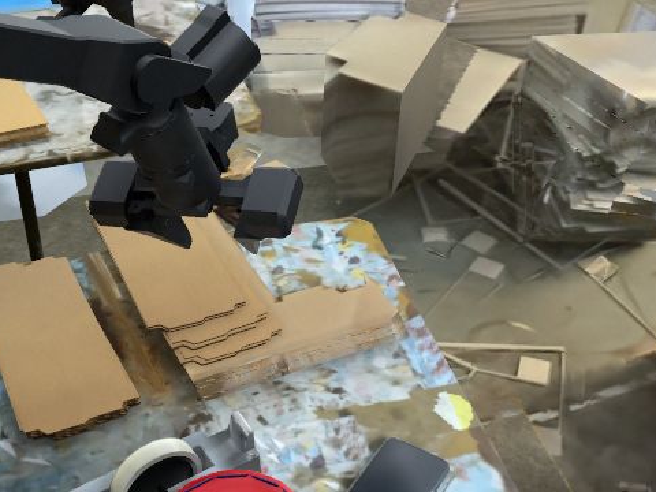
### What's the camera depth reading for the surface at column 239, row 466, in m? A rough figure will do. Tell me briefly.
Estimated at 0.9 m.

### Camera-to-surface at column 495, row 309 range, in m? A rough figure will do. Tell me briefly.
It's about 2.4 m away.

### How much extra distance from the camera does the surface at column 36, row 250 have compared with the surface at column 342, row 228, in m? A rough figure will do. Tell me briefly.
By about 0.5 m.

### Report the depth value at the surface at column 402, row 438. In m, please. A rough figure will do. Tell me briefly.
Looks like 1.1 m.

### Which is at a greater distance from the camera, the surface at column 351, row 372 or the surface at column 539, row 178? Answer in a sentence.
The surface at column 539, row 178 is the more distant one.

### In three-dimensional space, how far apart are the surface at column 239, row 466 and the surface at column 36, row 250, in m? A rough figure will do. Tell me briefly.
Around 1.1 m.

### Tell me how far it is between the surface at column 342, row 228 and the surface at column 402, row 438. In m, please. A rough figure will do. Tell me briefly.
Estimated: 0.4 m.

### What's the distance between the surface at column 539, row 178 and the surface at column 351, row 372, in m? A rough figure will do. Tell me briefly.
Around 1.8 m.

